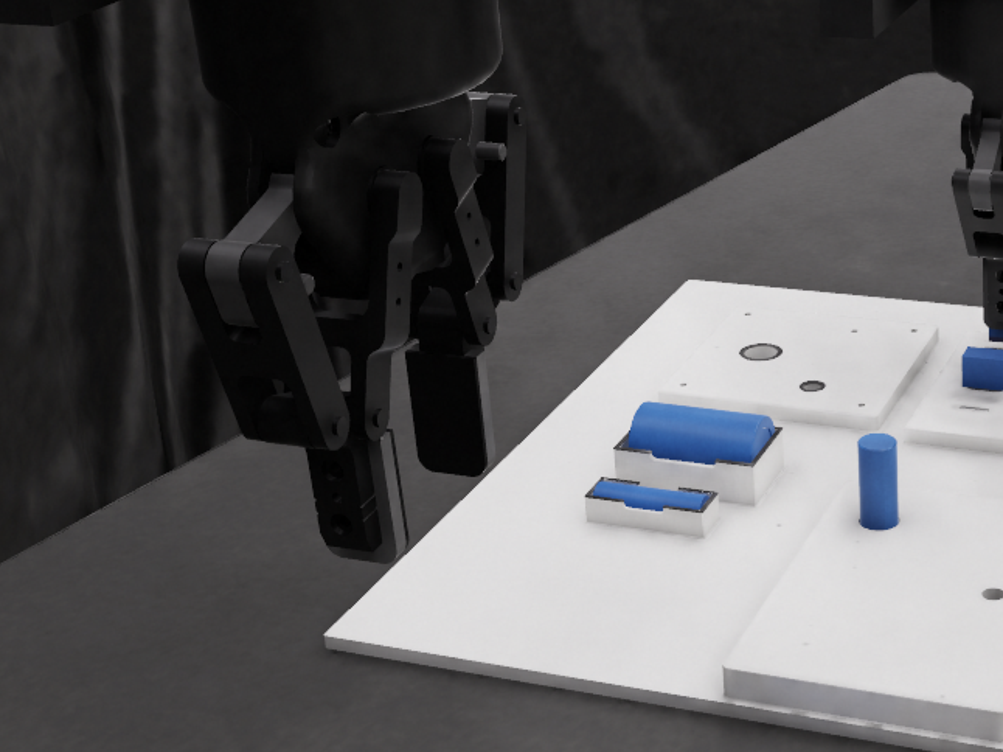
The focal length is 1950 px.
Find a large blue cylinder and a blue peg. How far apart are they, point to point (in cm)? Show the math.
Large blue cylinder: pixel (693, 428), depth ≈ 84.8 cm
Blue peg: pixel (879, 499), depth ≈ 78.6 cm
Difference in the image plane ≈ 8.3 cm
Depth difference = 84.8 - 78.6 = 6.2 cm
Distance = √(difference in the image plane² + depth difference²) = √(8.3² + 6.2²) = 10.4 cm
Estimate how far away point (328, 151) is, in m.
0.467
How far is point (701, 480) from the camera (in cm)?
84.7
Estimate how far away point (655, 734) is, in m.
0.702
